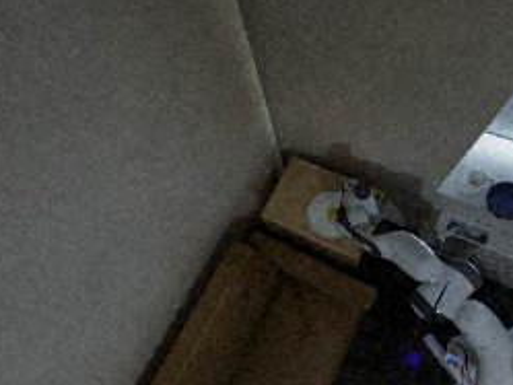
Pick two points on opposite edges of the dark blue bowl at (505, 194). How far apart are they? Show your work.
Actual size ≈ 18.5 cm
Opposite edges: (508, 181), (508, 220)
Size in the image = 220 − 181 = 39 px
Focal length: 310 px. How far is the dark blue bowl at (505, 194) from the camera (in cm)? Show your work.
Depth = focal length × actual size / size in the image = 310 × 18.5 / 39 = 147.1 cm
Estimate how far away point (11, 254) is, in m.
0.755
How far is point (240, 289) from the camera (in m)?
1.514
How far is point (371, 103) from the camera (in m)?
1.235
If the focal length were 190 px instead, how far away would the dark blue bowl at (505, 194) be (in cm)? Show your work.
Depth = focal length × actual size / size in the image = 190 × 18.5 / 39 = 90.1 cm
